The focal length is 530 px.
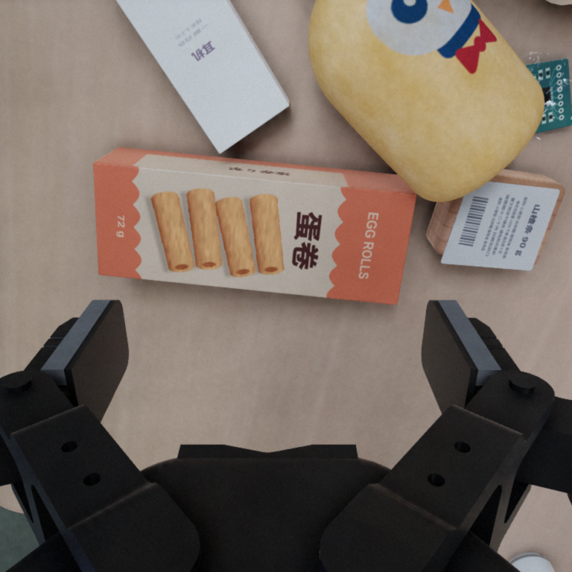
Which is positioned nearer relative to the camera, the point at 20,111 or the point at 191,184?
the point at 191,184

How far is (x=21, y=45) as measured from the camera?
37.7 cm

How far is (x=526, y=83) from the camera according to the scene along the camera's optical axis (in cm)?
31.5

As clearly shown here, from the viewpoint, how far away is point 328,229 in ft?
1.222

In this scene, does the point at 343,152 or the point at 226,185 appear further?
the point at 343,152

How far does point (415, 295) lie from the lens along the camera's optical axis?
458 millimetres

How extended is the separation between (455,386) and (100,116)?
1.177ft

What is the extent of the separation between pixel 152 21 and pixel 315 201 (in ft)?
0.509

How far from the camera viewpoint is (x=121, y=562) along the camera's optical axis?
0.204ft

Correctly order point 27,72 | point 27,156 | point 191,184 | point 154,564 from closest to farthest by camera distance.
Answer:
1. point 154,564
2. point 191,184
3. point 27,72
4. point 27,156

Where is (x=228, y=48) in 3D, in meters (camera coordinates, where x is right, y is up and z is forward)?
(-0.038, 0.154, 0.346)

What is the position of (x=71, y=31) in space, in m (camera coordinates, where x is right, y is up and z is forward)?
(-0.150, 0.178, 0.373)

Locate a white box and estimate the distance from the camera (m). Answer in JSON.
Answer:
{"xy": [242, 94], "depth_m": 0.358}

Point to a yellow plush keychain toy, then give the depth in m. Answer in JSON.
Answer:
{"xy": [472, 102], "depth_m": 0.302}

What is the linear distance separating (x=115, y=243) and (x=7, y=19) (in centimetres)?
17.2

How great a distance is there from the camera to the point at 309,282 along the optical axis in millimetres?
390

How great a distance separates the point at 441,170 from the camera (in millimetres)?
322

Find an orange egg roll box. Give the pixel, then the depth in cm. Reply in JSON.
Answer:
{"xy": [211, 243], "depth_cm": 37.7}

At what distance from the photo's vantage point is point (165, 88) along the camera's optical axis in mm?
388

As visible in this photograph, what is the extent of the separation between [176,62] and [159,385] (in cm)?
28.7

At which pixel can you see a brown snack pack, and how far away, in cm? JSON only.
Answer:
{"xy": [500, 240], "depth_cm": 39.3}
